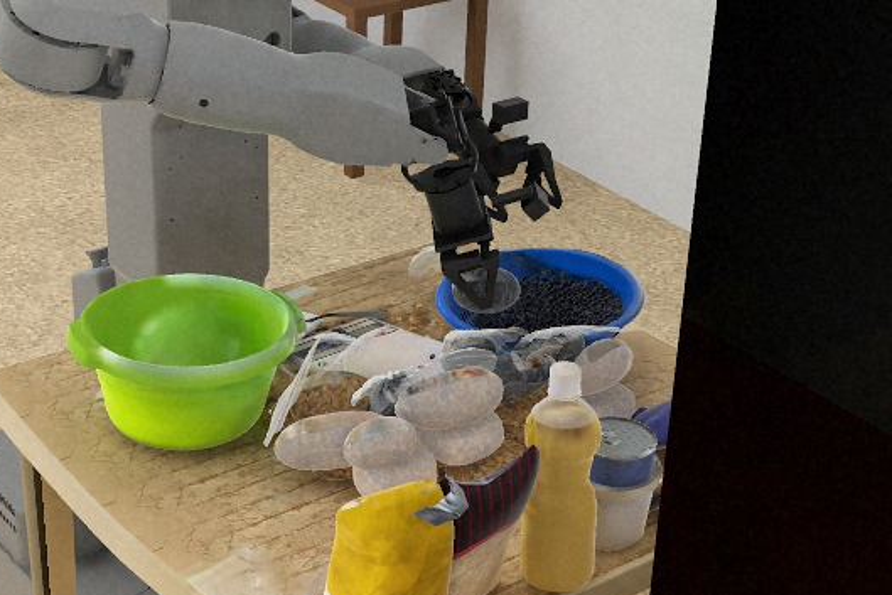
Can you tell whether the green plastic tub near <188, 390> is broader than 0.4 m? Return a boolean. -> False
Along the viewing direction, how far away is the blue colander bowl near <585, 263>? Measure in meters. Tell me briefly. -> It's about 2.46 m away.
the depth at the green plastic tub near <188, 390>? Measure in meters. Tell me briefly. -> Somewhere near 2.15 m.
